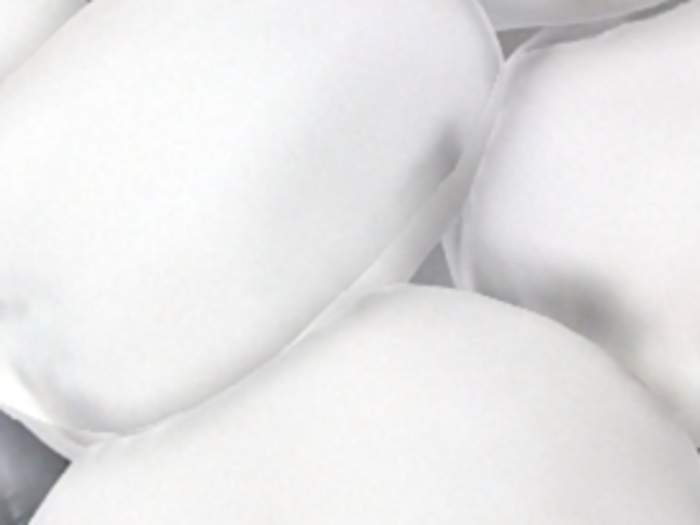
Please compute the straight-line distance between the spot at (274, 374) and the wrapped rice packet at pixel (191, 106). (in m)
Answer:
Approx. 0.042 m
What depth does the camera see the spot at (618, 37) at, in m?
Answer:
Approx. 0.180 m
Quick one: depth of the spot at (184, 405), in m?
Answer:
Approx. 0.156 m
Estimate the camera's range to the spot at (515, 132). (in m)
Answer:
Approx. 0.175 m
From the camera, how far is the wrapped rice packet at pixel (191, 106), in m?
Answer:
Approx. 0.167 m
